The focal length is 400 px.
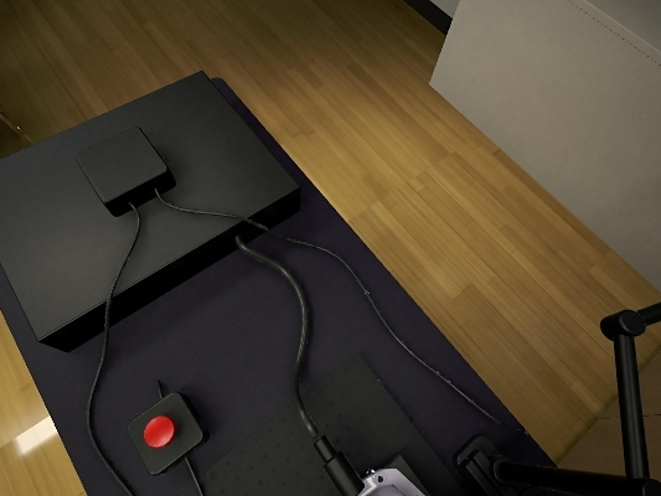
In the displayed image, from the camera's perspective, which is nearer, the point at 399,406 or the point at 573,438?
the point at 399,406

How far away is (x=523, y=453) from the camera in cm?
66.4

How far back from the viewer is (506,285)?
1.696 m

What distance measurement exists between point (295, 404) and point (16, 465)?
4.215 ft

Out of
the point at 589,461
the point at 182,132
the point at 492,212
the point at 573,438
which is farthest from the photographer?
the point at 492,212

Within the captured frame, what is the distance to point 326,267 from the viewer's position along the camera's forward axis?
30.54 inches

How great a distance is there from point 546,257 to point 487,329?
45.0 centimetres

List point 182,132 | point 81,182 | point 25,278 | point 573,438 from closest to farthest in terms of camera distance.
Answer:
point 25,278, point 81,182, point 182,132, point 573,438

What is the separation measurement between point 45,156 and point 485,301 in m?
1.529

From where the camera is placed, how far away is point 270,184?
739 mm

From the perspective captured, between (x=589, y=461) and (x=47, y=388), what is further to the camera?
(x=589, y=461)

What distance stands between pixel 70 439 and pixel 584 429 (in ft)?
5.306

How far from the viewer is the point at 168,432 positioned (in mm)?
570

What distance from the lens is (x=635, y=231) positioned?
167.3cm

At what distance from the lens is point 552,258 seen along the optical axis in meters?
1.766

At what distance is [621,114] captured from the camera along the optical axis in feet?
4.837

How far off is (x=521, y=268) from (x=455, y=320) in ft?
1.294

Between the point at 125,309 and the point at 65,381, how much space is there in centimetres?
14.5

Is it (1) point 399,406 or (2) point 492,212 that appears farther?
(2) point 492,212

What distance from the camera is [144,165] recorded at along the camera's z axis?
676 mm

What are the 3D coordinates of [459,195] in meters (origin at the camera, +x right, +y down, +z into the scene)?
(0.596, -0.243, 1.873)

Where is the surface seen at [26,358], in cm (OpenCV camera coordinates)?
(-50.2, 18.3, 66.5)

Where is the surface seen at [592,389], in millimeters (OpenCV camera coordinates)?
(990, 537, 1537)
